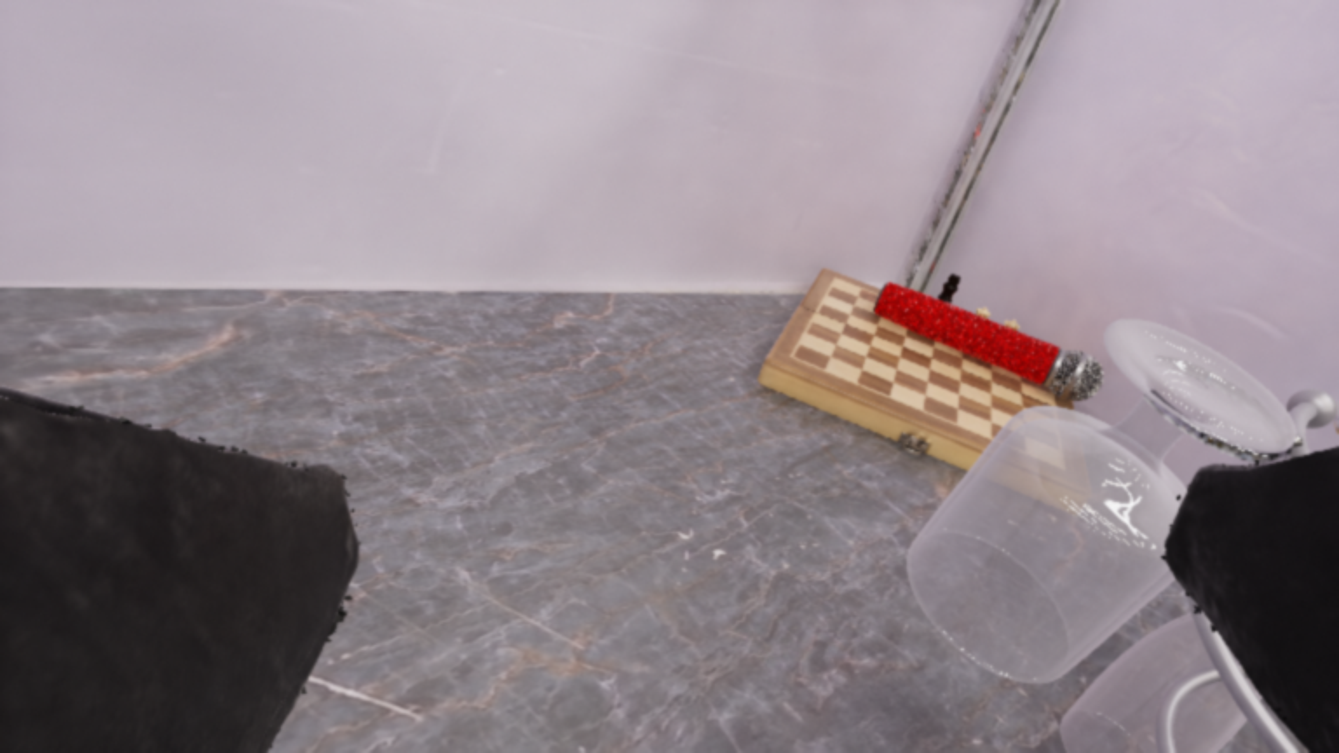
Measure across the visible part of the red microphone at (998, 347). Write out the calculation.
Actual span ≈ 23.1 cm
Edges: (875, 302), (1101, 385)
Span in the image = √((1101 - 875)² + (385 - 302)²) = 241 px
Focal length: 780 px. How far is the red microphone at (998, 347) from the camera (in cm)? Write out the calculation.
Depth = focal length · actual span / span in the image = 780 · 23.1 / 241 = 74.8 cm
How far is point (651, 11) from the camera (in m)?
0.679
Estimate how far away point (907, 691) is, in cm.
44.8
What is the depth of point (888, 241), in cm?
99.7
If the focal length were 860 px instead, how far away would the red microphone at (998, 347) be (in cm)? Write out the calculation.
Depth = focal length · actual span / span in the image = 860 · 23.1 / 241 = 82.4 cm
